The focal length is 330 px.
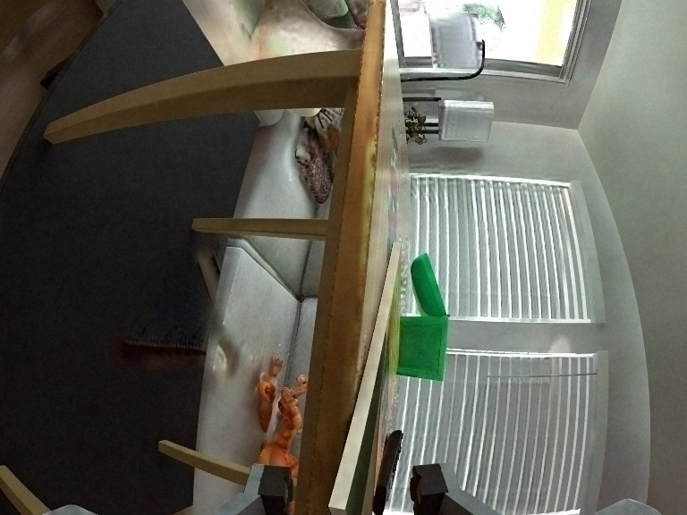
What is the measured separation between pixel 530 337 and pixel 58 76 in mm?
1882

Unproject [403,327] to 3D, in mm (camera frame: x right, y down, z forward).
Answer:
(71, 83, 384)

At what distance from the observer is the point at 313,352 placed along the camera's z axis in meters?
0.187

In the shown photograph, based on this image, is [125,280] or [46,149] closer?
[46,149]

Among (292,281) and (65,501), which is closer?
(65,501)

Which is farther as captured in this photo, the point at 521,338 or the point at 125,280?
the point at 521,338

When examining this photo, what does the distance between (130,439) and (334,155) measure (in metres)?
1.334

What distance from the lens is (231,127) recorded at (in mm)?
831

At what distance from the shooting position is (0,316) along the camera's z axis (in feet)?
0.897

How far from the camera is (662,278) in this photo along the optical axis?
1113 mm

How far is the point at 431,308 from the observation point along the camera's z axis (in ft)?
1.249

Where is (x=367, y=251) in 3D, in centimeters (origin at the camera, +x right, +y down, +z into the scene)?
(1.0, -0.2, 14.2)

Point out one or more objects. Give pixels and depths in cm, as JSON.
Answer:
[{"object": "green container", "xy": [427, 328], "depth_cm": 37.6}, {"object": "book", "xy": [356, 466], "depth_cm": 10.5}]

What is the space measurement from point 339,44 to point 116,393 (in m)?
1.199

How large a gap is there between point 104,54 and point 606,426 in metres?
2.191

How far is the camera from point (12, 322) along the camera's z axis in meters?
0.294

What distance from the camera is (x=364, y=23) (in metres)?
1.087

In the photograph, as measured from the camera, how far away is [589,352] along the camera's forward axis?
1319 millimetres
